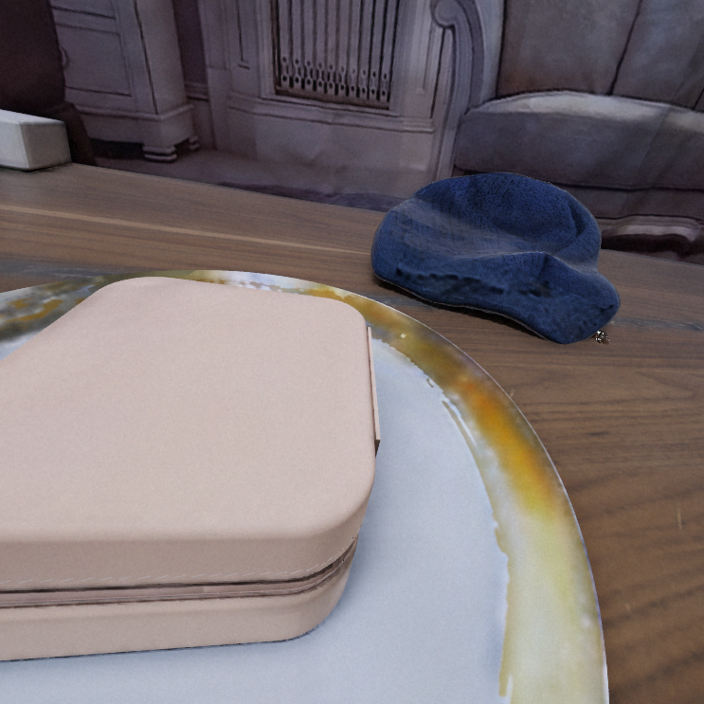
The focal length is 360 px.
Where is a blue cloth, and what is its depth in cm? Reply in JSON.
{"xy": [545, 279], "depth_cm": 28.9}
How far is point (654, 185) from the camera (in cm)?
62.3
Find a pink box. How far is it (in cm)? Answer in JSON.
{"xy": [101, 428], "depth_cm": 7.8}
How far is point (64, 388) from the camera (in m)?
0.085
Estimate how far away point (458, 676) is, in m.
0.092
